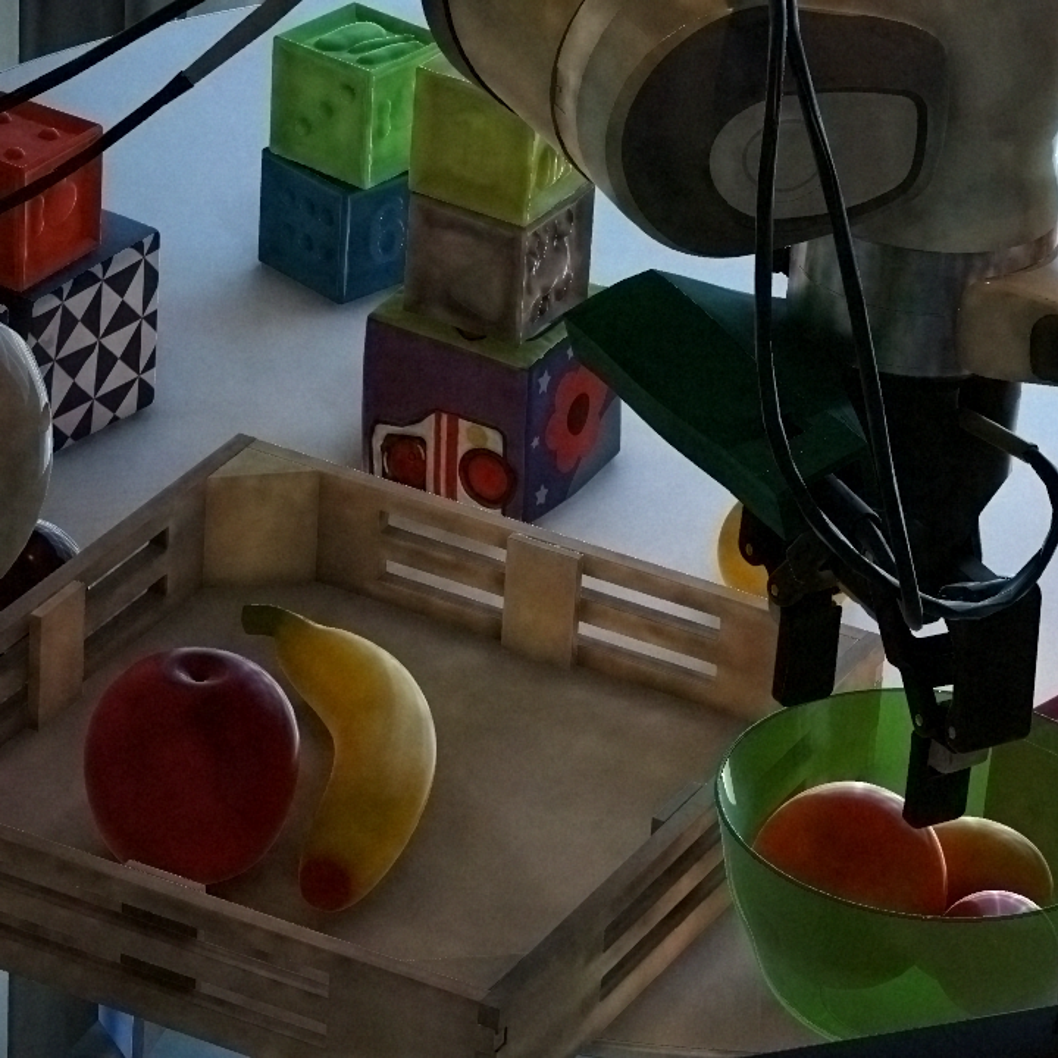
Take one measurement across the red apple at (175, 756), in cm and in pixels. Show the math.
Real size ≈ 7.6 cm
Endpoints: (87, 733), (295, 789)
Size in pixels = √((295 − 87)² + (789 − 733)²) = 215 px
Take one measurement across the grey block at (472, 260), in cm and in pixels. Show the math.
Real size ≈ 7.6 cm
Endpoints: (405, 256), (590, 267)
Size in pixels = √((590 − 405)² + (267 − 256)²) = 185 px
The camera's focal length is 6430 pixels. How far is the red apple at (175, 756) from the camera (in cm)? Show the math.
Distance from the camera = focal length × real size ÷ size in pixels = 6430 × 7.6 ÷ 215 = 227.3 cm
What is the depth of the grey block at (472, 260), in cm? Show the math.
Distance from the camera = focal length × real size ÷ size in pixels = 6430 × 7.6 ÷ 185 = 264.2 cm
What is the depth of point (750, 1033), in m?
2.258
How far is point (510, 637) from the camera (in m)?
2.462
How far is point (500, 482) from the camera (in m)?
2.549
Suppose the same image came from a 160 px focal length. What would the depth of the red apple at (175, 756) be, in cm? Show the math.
Distance from the camera = focal length × real size ÷ size in pixels = 160 × 7.6 ÷ 215 = 5.7 cm
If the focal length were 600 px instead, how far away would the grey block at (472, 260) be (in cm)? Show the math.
Distance from the camera = focal length × real size ÷ size in pixels = 600 × 7.6 ÷ 185 = 24.6 cm
